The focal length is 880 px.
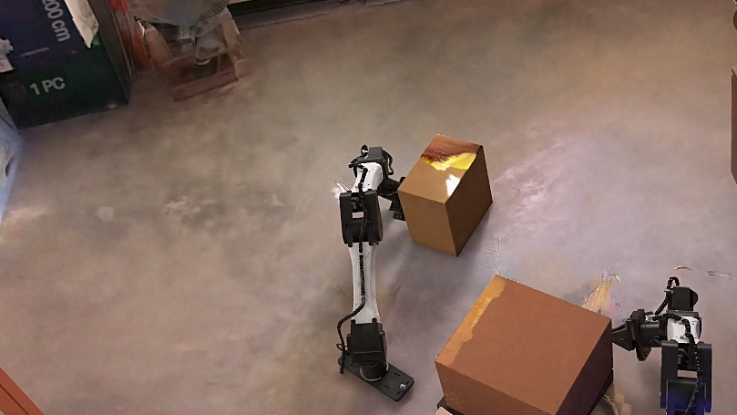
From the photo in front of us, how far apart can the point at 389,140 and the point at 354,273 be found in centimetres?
74.5

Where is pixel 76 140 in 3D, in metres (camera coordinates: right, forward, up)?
(-0.993, 3.082, 0.232)

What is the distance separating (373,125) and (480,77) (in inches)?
15.62

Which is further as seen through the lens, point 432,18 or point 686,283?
point 432,18

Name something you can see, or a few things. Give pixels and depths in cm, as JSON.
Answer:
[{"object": "cardboard box", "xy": [444, 189], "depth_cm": 226.5}, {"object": "brown box", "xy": [499, 370], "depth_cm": 185.9}]

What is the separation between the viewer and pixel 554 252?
7.664ft

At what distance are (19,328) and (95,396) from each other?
374 mm

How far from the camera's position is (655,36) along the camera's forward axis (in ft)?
9.414

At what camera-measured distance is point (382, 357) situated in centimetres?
210.7

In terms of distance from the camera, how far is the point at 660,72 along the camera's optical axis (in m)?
2.741

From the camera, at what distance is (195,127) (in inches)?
118.32

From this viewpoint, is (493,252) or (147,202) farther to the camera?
(147,202)

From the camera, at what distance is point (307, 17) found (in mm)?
3335

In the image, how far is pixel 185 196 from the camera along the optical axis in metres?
2.776

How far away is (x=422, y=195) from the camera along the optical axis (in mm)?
2268

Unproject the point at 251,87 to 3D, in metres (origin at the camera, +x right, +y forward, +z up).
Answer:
(-0.405, 3.100, 0.420)

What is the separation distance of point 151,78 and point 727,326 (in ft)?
7.078

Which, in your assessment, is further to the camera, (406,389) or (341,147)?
(341,147)
